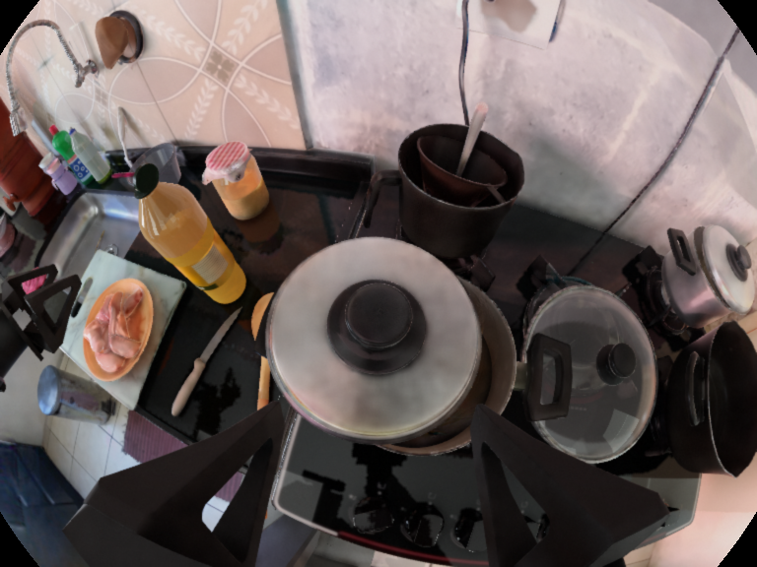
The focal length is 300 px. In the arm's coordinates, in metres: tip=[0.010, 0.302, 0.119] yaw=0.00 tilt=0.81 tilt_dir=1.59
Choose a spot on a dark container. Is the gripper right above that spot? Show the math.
Dark container: pixel (470, 233)
Going straight down, the gripper lands at: (378, 422)
Gap right in the image ≈ 0.096 m
Gap up in the image ≈ 0.200 m
Image right, in the arm's axes = (cos(yaw), sin(yaw)) = (cos(0.00), sin(0.00)) = (1.000, 0.000)
Image up, in the arm's axes = (-sin(yaw), cos(yaw)) = (0.000, 1.000)
Move = gap right × image right + gap up × image up = 0.096 × (1.000, 0.000) + 0.200 × (0.000, 1.000) = (0.096, 0.200) m
New position = tip + move = (0.010, 0.302) + (0.096, 0.200) = (0.106, 0.502) m
Length of the move = √(0.096² + 0.200²) = 0.222 m
Lined up (within 0.02 m)? 0.222 ≥ 0.02, so no
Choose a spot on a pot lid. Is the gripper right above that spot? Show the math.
Pot lid: pixel (400, 346)
Going straight down, the gripper lands at: (378, 422)
Gap right in the image ≈ 0.013 m
Gap up in the image ≈ 0.052 m
Image right, in the arm's axes = (cos(yaw), sin(yaw)) = (cos(0.00), sin(0.00)) = (1.000, 0.000)
Image up, in the arm's axes = (-sin(yaw), cos(yaw)) = (0.000, 1.000)
Move = gap right × image right + gap up × image up = 0.013 × (1.000, 0.000) + 0.052 × (0.000, 1.000) = (0.013, 0.052) m
New position = tip + move = (0.010, 0.302) + (0.013, 0.052) = (0.023, 0.354) m
Length of the move = √(0.013² + 0.052²) = 0.054 m
Lined up (within 0.02 m)? 0.054 ≥ 0.02, so no
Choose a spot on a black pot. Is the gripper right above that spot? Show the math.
Black pot: pixel (694, 396)
Going straight down, the gripper lands at: (378, 422)
Gap right in the image ≈ 0.392 m
Gap up in the image ≈ -0.018 m (measured in the arm's xy plane; from this camera angle, the point appears above the landing spot)
Image right, in the arm's axes = (cos(yaw), sin(yaw)) = (cos(0.00), sin(0.00)) = (1.000, 0.000)
Image up, in the arm's axes = (-sin(yaw), cos(yaw)) = (0.000, 1.000)
Move = gap right × image right + gap up × image up = 0.392 × (1.000, 0.000) + (-0.018) × (0.000, 1.000) = (0.392, -0.018) m
New position = tip + move = (0.010, 0.302) + (0.392, -0.018) = (0.402, 0.284) m
Length of the move = √(0.392² + (-0.018)²) = 0.392 m
Lined up (within 0.02 m)? 0.392 ≥ 0.02, so no
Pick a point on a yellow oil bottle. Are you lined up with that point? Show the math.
Yellow oil bottle: pixel (201, 255)
Going straight down, the gripper lands at: (378, 422)
Gap right in the image ≈ -0.227 m
Gap up in the image ≈ 0.171 m
Image right, in the arm's axes = (cos(yaw), sin(yaw)) = (cos(0.00), sin(0.00)) = (1.000, 0.000)
Image up, in the arm's axes = (-sin(yaw), cos(yaw)) = (0.000, 1.000)
Move = gap right × image right + gap up × image up = -0.227 × (1.000, 0.000) + 0.171 × (0.000, 1.000) = (-0.227, 0.171) m
New position = tip + move = (0.010, 0.302) + (-0.227, 0.171) = (-0.217, 0.473) m
Length of the move = √((-0.227)² + 0.171²) = 0.284 m
Lined up (within 0.02 m)? 0.284 ≥ 0.02, so no
